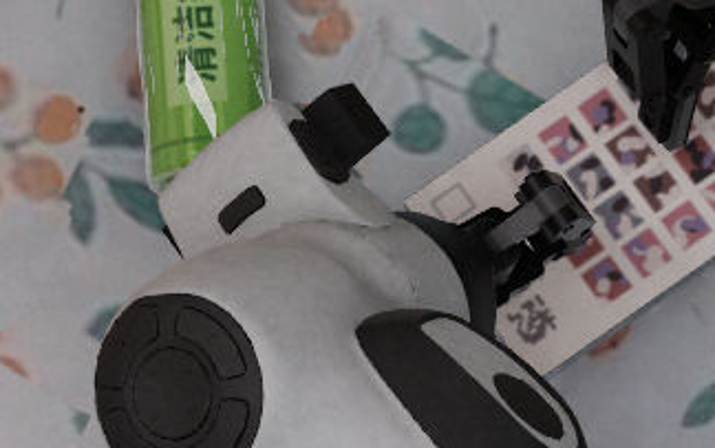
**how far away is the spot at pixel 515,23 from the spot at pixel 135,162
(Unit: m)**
around 0.18 m

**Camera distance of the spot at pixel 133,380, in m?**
around 1.59 m

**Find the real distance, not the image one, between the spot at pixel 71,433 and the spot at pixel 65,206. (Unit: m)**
around 0.10 m

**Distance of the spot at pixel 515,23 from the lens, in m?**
around 2.03 m

